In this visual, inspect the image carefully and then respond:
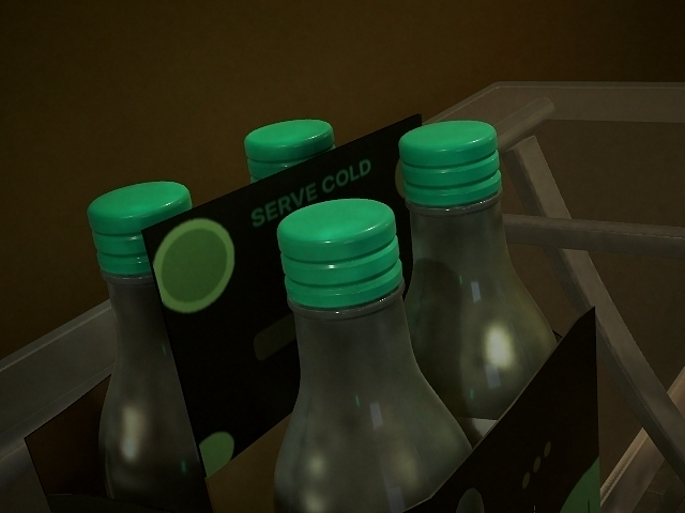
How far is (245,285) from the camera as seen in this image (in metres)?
0.254

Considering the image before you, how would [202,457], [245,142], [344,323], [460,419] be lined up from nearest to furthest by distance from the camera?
[344,323] → [202,457] → [460,419] → [245,142]

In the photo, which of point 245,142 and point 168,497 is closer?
point 168,497

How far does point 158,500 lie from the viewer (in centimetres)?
26.4

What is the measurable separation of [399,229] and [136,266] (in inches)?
3.32

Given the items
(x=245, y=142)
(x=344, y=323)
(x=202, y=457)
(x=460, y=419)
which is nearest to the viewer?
(x=344, y=323)

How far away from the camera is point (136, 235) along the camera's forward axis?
9.90 inches

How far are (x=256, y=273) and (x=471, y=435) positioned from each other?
0.069 metres

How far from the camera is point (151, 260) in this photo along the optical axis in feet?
0.758

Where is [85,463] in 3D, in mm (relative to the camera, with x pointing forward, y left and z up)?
(284, 69, -55)

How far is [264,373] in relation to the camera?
0.263 m

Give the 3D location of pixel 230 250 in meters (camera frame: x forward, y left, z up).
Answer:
(0.249, 0.026, 0.001)

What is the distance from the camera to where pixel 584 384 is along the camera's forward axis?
0.963 feet

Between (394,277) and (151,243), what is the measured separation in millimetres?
53

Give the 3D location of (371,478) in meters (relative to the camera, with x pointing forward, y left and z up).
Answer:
(0.226, -0.006, -0.047)

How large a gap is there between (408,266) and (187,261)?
9.2cm

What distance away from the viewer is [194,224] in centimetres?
23.9

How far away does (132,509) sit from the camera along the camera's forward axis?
0.258 metres

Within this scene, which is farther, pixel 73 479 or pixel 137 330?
pixel 73 479

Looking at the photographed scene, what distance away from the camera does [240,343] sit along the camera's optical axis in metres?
0.255

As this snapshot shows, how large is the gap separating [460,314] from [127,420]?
0.290 feet

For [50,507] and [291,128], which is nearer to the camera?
[50,507]

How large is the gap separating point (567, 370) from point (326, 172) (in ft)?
0.269
